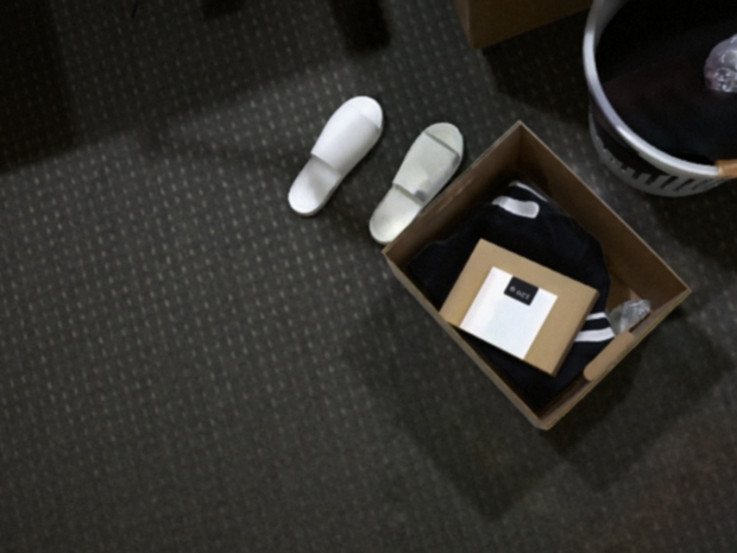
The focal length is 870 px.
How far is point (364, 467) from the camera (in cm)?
167.2
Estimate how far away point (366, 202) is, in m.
1.734
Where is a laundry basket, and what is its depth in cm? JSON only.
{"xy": [598, 11], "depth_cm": 136.1}
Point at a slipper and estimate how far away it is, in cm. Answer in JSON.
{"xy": [430, 151], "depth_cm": 166.3}
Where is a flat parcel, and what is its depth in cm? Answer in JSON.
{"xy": [536, 302], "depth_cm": 149.5}
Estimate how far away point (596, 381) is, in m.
1.393
